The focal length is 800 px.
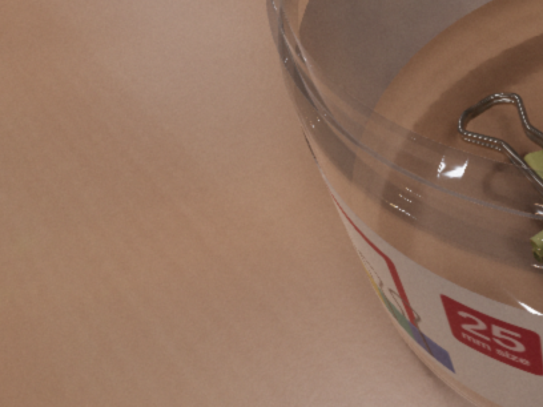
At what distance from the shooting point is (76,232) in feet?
0.599

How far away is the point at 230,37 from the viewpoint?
20.4 cm

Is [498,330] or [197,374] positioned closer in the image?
[498,330]

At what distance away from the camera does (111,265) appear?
174 millimetres

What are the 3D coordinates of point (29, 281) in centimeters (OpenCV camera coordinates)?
(-5.3, 1.7, 17.9)

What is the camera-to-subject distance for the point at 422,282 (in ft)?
0.321

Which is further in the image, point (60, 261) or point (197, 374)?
point (60, 261)

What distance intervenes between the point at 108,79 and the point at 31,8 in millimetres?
49

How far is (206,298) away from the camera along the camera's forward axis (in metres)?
0.161

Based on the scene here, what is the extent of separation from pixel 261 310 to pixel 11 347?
5.5 cm

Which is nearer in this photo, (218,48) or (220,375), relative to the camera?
(220,375)

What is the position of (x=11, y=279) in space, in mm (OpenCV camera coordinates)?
(-58, 17, 181)

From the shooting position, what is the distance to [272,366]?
0.147m

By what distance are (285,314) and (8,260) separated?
70 mm

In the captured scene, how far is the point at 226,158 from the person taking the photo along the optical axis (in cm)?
18.1

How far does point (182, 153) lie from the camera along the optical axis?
0.610 ft

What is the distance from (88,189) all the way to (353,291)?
0.238 ft
